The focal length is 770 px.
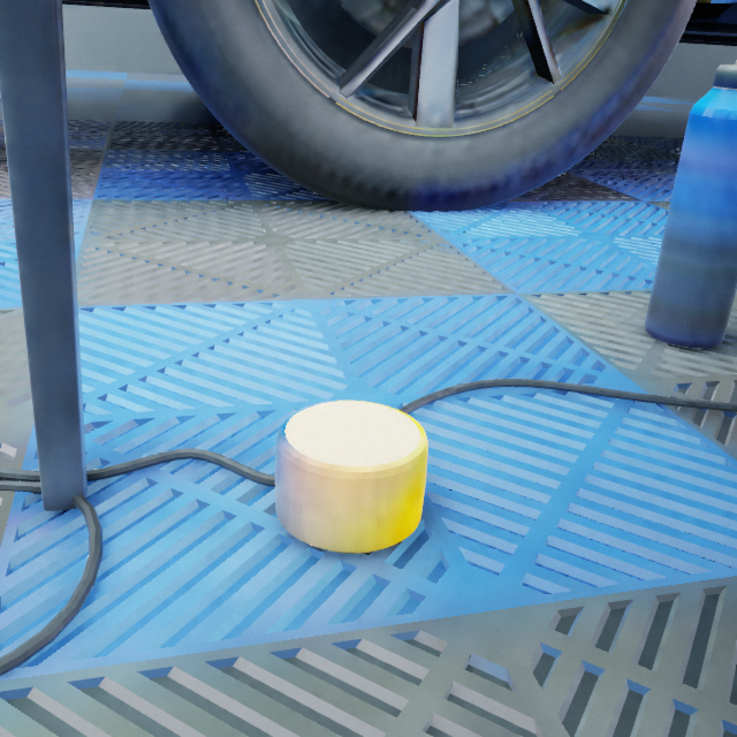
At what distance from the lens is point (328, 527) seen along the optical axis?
0.345 meters

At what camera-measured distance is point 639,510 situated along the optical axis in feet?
1.322

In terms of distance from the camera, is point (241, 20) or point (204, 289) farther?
point (241, 20)

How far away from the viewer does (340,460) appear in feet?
1.116

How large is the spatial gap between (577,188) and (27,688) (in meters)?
1.152

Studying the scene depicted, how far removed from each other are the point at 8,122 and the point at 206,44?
635mm

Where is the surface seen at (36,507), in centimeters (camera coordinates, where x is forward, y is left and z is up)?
(37.1, 16.0, -6.7)

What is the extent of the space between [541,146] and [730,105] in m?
0.469

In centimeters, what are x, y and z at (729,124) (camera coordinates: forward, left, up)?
(54.7, -25.6, 17.3)

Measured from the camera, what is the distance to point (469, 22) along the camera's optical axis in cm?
99.7

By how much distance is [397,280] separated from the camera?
2.426 feet

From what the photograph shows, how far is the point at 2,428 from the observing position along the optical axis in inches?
17.20

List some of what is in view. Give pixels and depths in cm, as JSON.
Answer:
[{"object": "dark chair", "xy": [35, 120], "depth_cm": 29.4}, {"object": "small yellow cylinder", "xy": [358, 519], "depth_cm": 34.2}]

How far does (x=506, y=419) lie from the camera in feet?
1.592

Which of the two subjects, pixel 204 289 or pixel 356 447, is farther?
pixel 204 289

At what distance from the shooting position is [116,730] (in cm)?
25.9

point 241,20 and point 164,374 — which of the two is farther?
point 241,20

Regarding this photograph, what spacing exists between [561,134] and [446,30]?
202 millimetres
